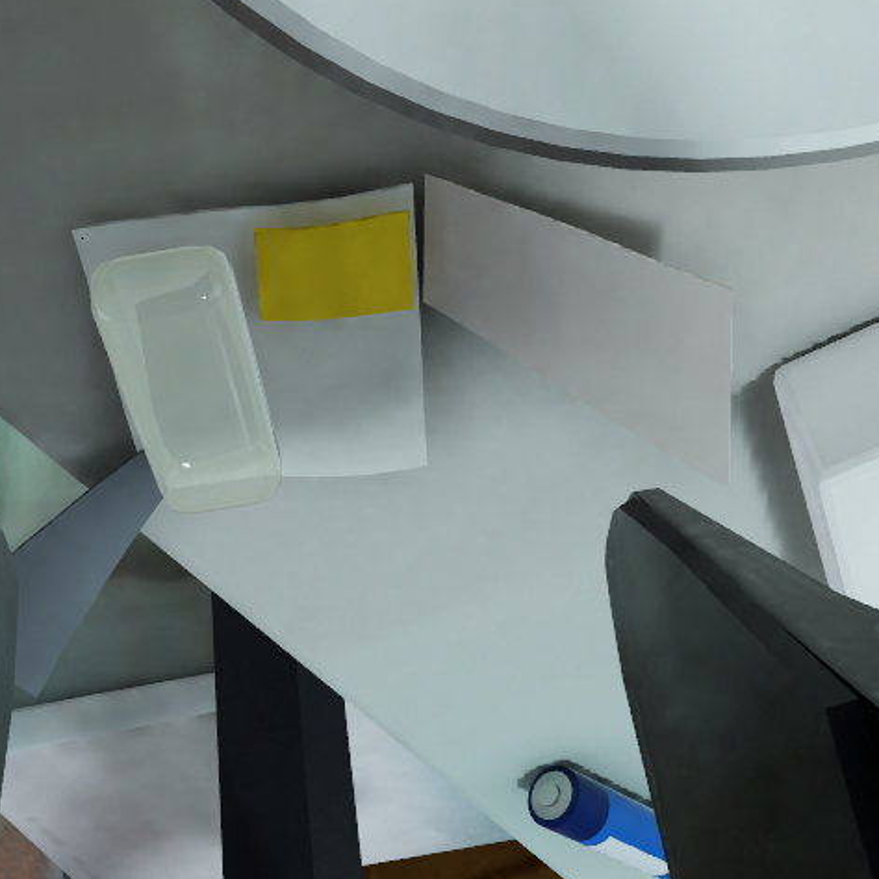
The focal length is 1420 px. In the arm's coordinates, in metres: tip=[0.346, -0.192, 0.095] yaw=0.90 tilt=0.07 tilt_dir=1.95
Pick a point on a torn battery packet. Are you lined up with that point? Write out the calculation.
Torn battery packet: at (229, 299)
Where the gripper would land: (265, 130)
Gap right in the image ≈ -0.006 m
Gap up in the image ≈ -0.016 m
Image right, in the arm's axes = (cos(yaw), sin(yaw)) = (cos(0.90), sin(0.90)) = (0.622, 0.783)
Image up, in the arm's axes = (-sin(yaw), cos(yaw)) = (-0.783, 0.622)
Move = gap right × image right + gap up × image up = -0.006 × (0.622, 0.783) + (-0.016) × (-0.783, 0.622) = (0.009, -0.015) m
Goal = tip + move = (0.346, -0.192) + (0.009, -0.015) = (0.355, -0.207) m
Length of the move = √(0.009² + (-0.015)²) = 0.017 m
Lined up (within 0.02 m)? 0.017 < 0.02, so yes
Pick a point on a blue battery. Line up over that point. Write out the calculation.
Blue battery: at (633, 826)
Where the gripper would land: (265, 130)
Gap right in the image ≈ 0.073 m
Gap up in the image ≈ -0.190 m
Image right, in the arm's axes = (cos(yaw), sin(yaw)) = (cos(0.90), sin(0.90)) = (0.622, 0.783)
Image up, in the arm's axes = (-sin(yaw), cos(yaw)) = (-0.783, 0.622)
Move = gap right × image right + gap up × image up = 0.073 × (0.622, 0.783) + (-0.190) × (-0.783, 0.622) = (0.194, -0.061) m
Goal = tip + move = (0.346, -0.192) + (0.194, -0.061) = (0.540, -0.253) m
Length of the move = √(0.194² + (-0.061)²) = 0.203 m
Lined up already (within 0.02 m)? 0.203 ≥ 0.02, so no
